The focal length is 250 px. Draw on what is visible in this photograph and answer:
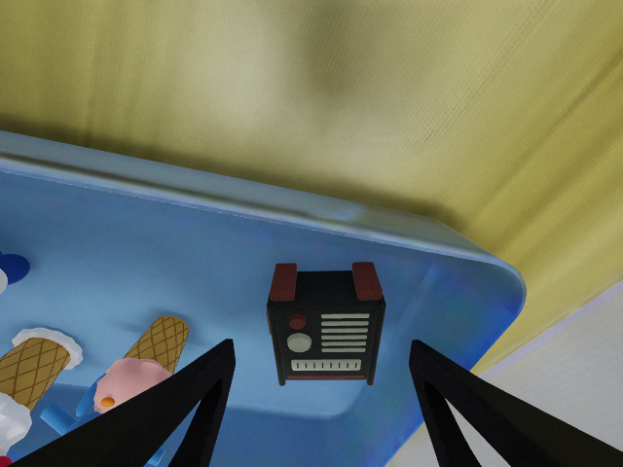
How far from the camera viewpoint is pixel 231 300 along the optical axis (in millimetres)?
134

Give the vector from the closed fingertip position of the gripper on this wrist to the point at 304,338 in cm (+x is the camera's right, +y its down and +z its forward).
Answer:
(-0.8, -0.5, 0.1)

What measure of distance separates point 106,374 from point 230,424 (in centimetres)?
10.2

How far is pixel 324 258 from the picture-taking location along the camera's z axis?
12.0 centimetres

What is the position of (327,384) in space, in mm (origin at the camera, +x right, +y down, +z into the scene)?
(11, 105, 172)

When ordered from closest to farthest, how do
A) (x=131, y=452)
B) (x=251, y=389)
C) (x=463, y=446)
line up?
(x=131, y=452) → (x=463, y=446) → (x=251, y=389)

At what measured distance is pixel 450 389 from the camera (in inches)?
2.99

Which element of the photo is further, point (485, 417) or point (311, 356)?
point (311, 356)

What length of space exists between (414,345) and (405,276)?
1.33 inches

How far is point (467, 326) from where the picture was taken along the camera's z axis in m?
0.098

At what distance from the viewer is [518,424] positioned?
0.175ft

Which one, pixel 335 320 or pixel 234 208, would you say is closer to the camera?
pixel 234 208

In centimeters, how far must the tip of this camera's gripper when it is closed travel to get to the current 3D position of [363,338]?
1.9

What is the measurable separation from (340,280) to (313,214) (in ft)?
0.159

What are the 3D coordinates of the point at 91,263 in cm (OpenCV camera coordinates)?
(-10.8, 1.5, 12.2)

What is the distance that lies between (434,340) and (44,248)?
0.616ft

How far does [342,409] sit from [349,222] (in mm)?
177

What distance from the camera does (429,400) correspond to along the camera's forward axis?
0.295ft

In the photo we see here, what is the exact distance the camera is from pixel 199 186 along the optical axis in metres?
0.077

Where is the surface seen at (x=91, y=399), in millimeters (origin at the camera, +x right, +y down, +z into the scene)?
(-90, 68, 102)

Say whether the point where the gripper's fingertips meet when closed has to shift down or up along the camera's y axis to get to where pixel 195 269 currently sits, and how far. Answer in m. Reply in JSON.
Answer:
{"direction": "up", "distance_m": 0.033}

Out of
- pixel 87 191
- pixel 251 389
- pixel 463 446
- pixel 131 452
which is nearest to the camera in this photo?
pixel 131 452

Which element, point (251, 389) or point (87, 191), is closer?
point (87, 191)

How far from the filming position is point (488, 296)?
0.092 metres

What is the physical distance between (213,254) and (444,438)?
113 mm

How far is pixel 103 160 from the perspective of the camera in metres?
0.082

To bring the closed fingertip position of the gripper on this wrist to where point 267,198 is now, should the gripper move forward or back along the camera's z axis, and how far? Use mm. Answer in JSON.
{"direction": "back", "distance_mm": 28}
